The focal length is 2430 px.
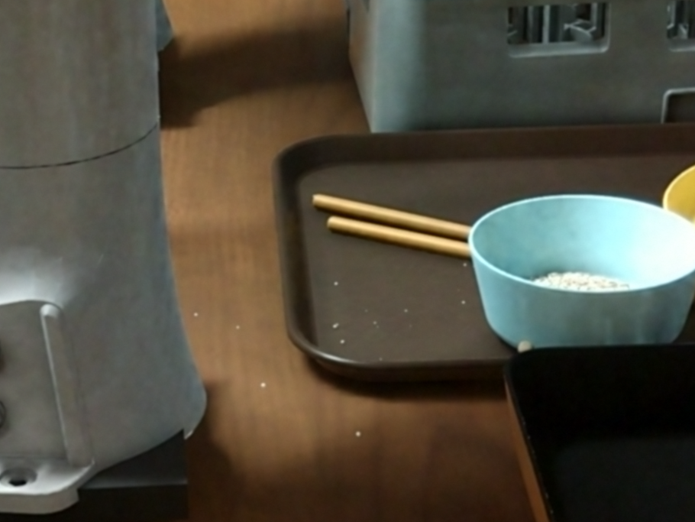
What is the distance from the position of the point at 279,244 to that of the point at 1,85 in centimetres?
33.9

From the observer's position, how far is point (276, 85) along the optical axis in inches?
61.70

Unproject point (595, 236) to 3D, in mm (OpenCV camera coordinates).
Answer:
(130, -13, 1273)

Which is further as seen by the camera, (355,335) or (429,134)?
(429,134)

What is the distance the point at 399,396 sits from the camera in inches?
46.53

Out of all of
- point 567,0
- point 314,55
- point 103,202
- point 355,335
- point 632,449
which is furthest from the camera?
point 314,55

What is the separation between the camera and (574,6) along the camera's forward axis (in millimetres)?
1652

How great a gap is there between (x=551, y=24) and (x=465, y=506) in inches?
19.12

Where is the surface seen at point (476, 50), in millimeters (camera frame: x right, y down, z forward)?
(76, -124, 1435)

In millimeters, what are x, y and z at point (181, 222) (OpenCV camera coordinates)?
(-94, -22, 1370)

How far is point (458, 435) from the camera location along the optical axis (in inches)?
45.14

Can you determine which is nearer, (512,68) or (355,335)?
(355,335)

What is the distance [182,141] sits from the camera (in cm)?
148.0

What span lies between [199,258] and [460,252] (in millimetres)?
143

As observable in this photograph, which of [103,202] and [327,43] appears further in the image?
[327,43]

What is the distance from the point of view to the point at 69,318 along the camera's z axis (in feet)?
3.31

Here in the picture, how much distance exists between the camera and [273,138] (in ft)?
4.87

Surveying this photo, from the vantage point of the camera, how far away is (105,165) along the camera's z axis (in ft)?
3.31

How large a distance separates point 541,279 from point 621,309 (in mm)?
96

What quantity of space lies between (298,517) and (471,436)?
109 millimetres

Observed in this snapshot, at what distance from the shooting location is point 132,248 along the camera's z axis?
1.03 m

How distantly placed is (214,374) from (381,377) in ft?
0.28

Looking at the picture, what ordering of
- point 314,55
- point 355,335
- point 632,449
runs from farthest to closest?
point 314,55, point 355,335, point 632,449
